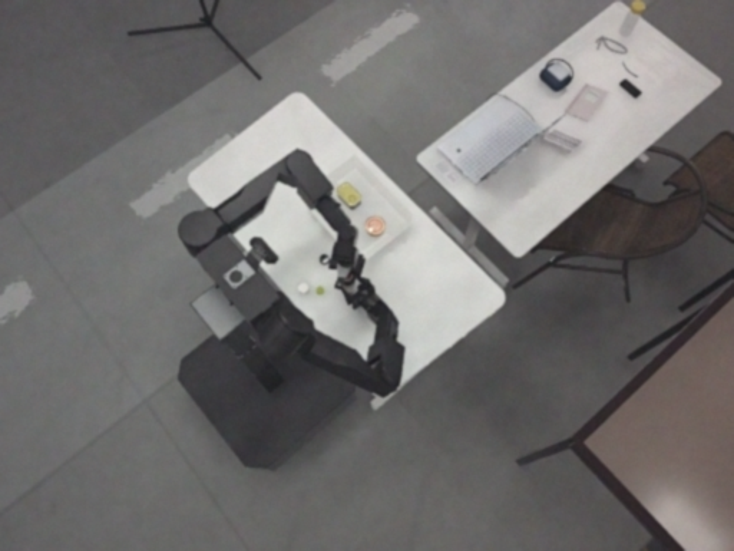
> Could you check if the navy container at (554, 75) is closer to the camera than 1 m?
no
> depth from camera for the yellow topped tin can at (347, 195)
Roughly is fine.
2.4 m
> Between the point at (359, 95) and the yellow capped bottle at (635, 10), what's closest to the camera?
the yellow capped bottle at (635, 10)
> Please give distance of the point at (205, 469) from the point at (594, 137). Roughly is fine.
2.2 m
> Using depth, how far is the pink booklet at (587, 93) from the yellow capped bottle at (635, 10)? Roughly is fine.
0.4 m
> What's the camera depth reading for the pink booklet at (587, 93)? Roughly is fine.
2.7 m
